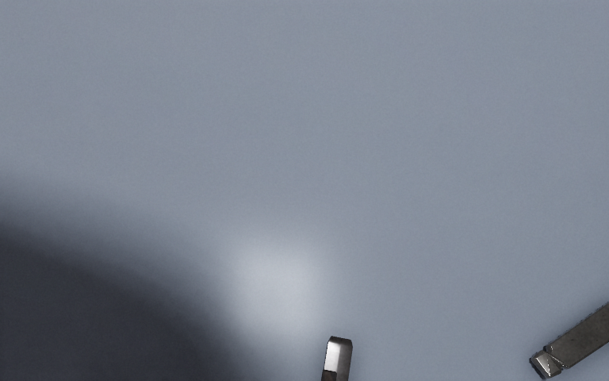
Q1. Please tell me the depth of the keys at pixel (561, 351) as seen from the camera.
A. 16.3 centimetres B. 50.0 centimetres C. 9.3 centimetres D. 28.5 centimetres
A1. C.

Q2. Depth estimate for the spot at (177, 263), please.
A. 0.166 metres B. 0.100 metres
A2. B.

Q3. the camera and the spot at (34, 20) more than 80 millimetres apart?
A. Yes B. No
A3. A.

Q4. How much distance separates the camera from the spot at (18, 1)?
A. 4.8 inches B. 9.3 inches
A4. A.

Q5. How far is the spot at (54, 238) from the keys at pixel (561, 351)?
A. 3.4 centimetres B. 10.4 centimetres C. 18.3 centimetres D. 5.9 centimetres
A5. B.

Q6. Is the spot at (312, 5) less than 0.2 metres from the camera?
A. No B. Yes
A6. B.

